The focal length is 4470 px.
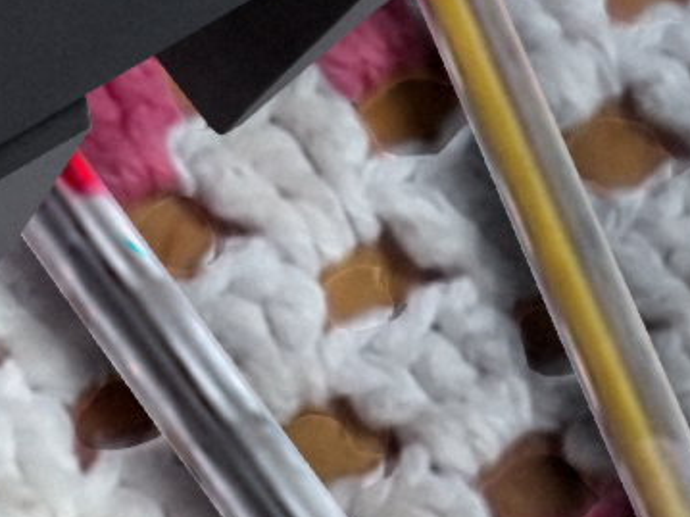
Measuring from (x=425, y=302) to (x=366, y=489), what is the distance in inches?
0.80

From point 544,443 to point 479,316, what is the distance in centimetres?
1.4

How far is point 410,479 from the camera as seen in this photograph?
1.390 feet

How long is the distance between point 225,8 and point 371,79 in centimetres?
10.5

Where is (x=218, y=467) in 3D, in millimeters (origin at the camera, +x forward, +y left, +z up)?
(412, 12, -19)

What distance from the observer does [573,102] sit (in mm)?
443

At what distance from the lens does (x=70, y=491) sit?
1.386 ft

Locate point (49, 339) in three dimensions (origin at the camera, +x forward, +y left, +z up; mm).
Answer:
(430, 28, -8)

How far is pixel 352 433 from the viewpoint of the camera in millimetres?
428

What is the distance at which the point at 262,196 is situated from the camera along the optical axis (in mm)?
437

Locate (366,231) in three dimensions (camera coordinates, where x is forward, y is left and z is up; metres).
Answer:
(0.435, -0.002, 0.003)

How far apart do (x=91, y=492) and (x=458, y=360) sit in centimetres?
3.7

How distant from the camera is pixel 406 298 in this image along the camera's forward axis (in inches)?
17.07

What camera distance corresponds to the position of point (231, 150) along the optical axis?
440mm

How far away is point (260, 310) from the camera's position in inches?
17.00

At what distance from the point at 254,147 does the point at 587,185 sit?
0.108 feet

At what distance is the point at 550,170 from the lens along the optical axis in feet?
1.403

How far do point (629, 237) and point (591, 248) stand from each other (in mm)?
12
